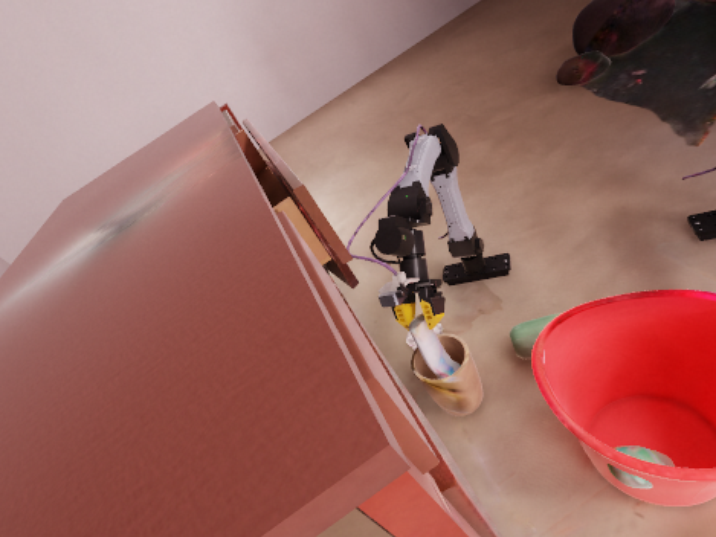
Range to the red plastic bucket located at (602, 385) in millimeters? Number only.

747

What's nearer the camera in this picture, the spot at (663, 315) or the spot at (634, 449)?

spot at (634, 449)

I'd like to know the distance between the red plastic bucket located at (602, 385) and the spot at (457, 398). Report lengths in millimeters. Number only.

276

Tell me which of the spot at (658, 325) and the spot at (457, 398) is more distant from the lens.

spot at (457, 398)

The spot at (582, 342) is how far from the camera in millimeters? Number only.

694

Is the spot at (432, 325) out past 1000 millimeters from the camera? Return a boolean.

False

